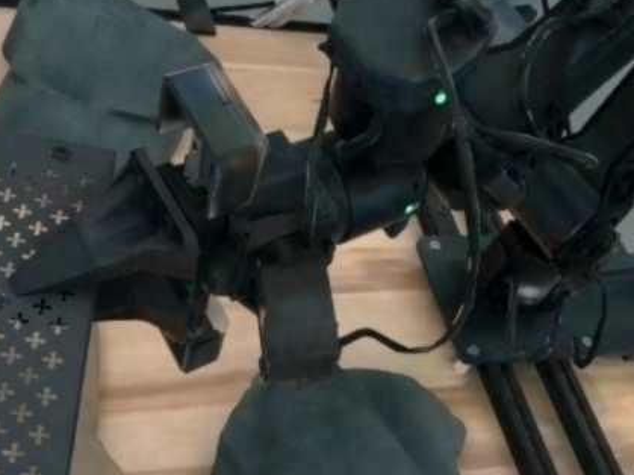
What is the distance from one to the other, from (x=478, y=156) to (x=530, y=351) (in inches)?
13.08

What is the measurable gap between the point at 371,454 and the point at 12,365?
0.274 metres

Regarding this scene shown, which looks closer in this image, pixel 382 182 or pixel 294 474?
pixel 382 182

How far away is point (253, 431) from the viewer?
549mm

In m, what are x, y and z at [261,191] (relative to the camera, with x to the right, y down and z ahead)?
(-0.026, -0.021, 0.401)

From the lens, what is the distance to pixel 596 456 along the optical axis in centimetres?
67.2

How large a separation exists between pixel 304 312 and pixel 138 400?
0.277 m

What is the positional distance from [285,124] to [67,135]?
223mm

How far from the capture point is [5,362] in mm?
343

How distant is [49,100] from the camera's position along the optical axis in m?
0.700

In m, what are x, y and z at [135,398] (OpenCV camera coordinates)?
(-0.127, 0.112, 0.608)

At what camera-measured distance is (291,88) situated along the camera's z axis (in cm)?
86.4

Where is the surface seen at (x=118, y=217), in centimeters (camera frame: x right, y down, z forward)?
(-8.7, -0.9, 38.1)

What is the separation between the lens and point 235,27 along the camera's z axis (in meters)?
0.898

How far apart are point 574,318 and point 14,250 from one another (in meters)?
0.515

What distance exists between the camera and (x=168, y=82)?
13.63 inches

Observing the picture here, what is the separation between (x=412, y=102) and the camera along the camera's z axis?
36.3 centimetres

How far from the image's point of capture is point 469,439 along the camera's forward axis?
671 mm

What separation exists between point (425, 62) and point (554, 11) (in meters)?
0.132
